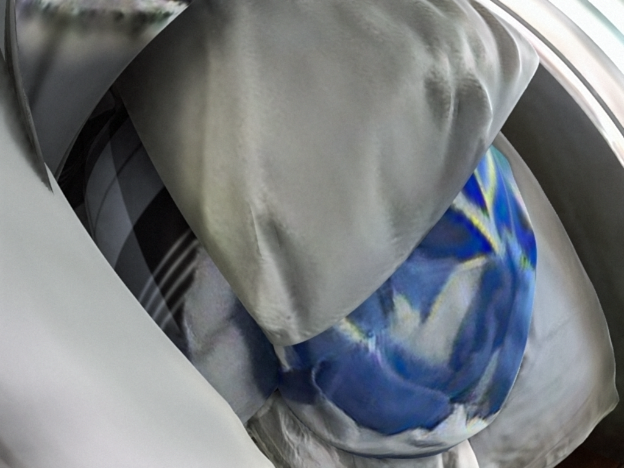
The picture puts point (26, 217) at a depth of 6.9 centimeters.
Measured from the camera, point (300, 154) is 18.6 centimeters away.
Comparing point (430, 318) with point (267, 163), the object at greater depth is point (430, 318).
Along the camera's viewing axis, point (394, 222) is 18.6 centimeters out.
The straight-line distance between point (267, 163) and point (394, 222) is 9.2 centimeters.
